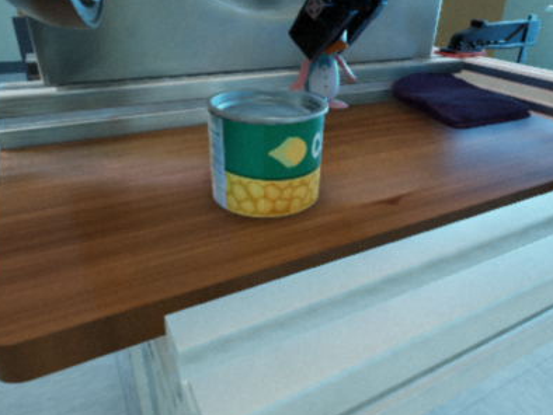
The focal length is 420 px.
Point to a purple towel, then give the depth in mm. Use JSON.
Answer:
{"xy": [421, 96], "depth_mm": 403}

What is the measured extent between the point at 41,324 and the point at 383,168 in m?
0.216

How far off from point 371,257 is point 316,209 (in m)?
0.104

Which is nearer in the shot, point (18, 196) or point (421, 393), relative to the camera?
point (421, 393)

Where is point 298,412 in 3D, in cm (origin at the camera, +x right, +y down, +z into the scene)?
(0.5, 4.5, 9.5)

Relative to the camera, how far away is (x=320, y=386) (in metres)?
0.096

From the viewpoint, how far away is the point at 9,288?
18.0 centimetres

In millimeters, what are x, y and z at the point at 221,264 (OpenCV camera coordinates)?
(-25, 25, 194)

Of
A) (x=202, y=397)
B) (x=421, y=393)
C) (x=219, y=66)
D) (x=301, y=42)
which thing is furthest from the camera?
(x=219, y=66)

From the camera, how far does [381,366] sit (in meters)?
0.103

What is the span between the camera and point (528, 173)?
0.939 ft

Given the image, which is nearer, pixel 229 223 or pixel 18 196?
pixel 229 223

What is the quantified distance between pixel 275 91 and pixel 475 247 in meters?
0.156

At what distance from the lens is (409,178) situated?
0.904ft

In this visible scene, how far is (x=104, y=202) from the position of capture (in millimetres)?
243

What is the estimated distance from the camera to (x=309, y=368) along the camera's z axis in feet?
0.322

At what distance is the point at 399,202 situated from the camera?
9.71 inches

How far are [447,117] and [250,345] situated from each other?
0.316 metres
